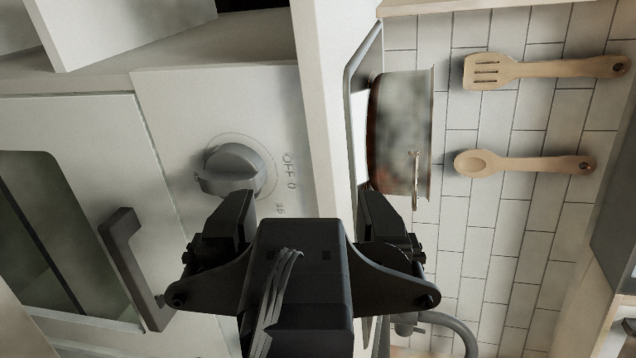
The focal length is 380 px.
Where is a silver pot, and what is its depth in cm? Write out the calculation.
Position in the image: (410, 108)
Endpoints: (397, 195), (401, 71)
Apparent size = sqrt((401 - 397)**2 + (195 - 71)**2) = 124 px
Real size ~ 10.5 cm
Depth = focal length * real size / apparent size = 380 * 10.5 / 124 = 32.2 cm
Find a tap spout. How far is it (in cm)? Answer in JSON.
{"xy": [472, 341], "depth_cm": 58.9}
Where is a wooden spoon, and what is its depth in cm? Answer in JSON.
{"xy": [472, 161], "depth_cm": 46.5}
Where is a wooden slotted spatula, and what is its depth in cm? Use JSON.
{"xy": [494, 79], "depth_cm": 40.6}
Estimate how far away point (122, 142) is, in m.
0.266
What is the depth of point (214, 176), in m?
0.233
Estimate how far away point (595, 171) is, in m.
0.453
